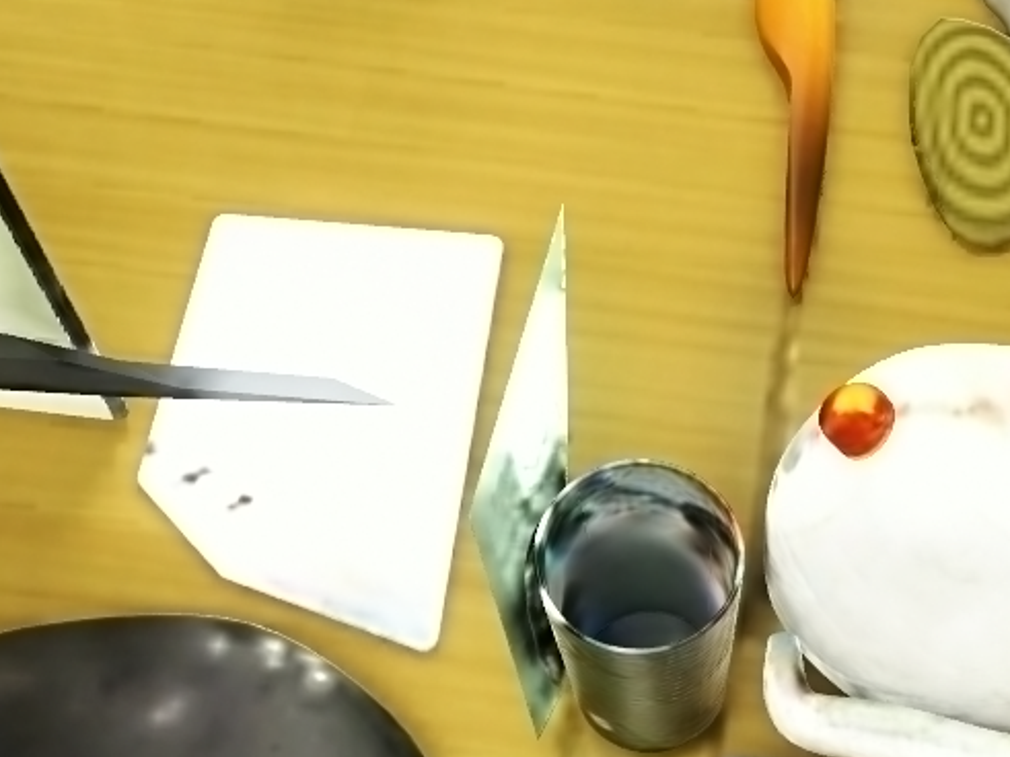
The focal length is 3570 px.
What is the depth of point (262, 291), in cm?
163.9
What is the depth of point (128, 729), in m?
1.50
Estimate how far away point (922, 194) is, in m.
1.65
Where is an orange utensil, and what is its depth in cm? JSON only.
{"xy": [792, 38], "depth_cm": 167.8}
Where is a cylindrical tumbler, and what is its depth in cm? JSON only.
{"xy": [601, 579], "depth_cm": 151.4}
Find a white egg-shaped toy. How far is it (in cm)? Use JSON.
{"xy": [996, 574], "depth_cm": 137.0}
